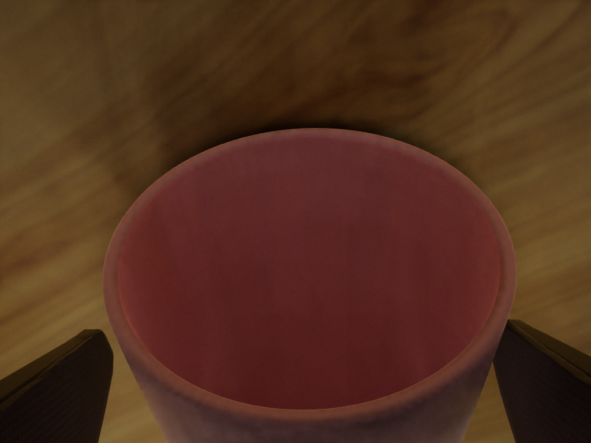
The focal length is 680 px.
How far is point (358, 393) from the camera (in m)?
0.209
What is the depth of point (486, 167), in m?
0.171
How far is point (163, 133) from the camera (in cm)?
16.5
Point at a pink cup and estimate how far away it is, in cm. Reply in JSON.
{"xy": [254, 248], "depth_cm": 17.7}
